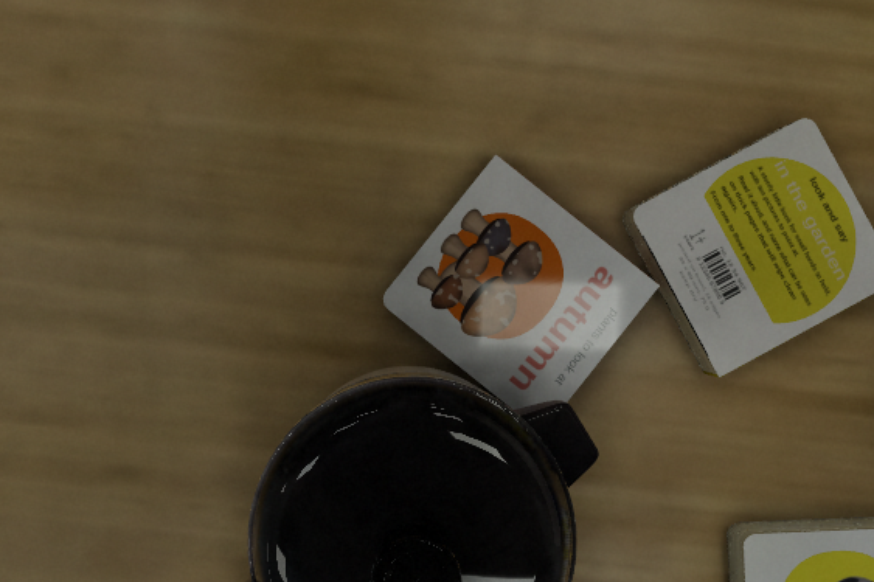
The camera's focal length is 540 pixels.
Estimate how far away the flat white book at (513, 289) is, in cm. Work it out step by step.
Physical size ≈ 9.9 cm
Edge pixels: (437, 228), (600, 359)
Size in pixels = √((600 - 437)² + (359 - 228)²) = 209 px
Distance = focal length · physical size / size in pixels = 540 · 9.9 / 209 = 25.6 cm
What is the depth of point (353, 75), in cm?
27.0
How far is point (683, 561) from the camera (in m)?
0.267
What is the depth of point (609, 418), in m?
0.268
